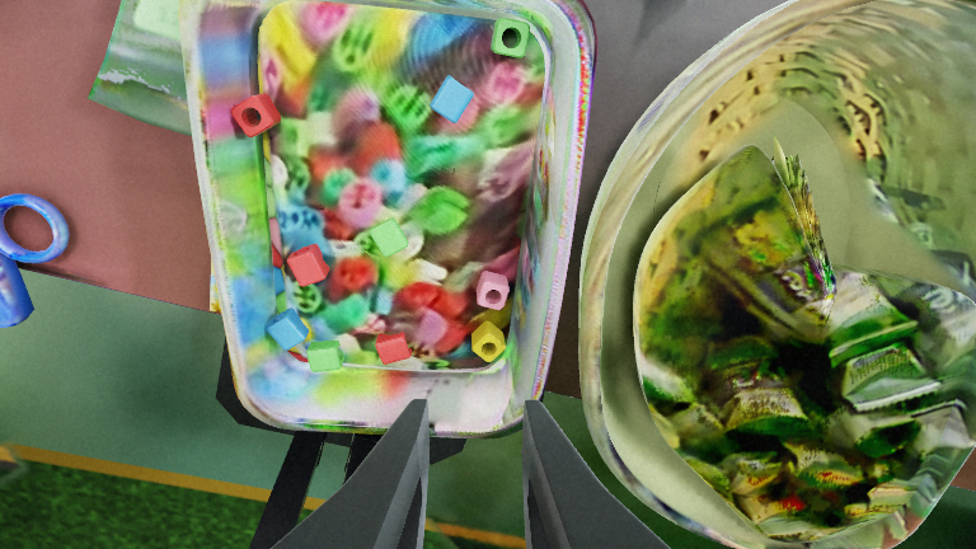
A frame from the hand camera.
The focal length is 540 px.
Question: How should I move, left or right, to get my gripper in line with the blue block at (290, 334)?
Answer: left

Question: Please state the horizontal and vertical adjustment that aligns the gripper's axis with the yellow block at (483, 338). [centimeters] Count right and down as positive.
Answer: (0.1, 4.9)

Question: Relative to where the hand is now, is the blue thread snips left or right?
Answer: left

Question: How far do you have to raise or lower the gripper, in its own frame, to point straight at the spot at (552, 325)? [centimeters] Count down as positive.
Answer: 3.4

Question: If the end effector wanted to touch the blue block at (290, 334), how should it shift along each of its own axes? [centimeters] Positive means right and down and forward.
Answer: (-7.5, 4.5, 9.3)

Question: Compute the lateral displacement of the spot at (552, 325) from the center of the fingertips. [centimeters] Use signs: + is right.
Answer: 2.7

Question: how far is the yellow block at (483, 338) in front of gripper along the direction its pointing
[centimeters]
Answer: 9.6

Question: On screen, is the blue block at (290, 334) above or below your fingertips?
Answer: above

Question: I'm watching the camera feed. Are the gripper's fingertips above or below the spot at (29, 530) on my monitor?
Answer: above

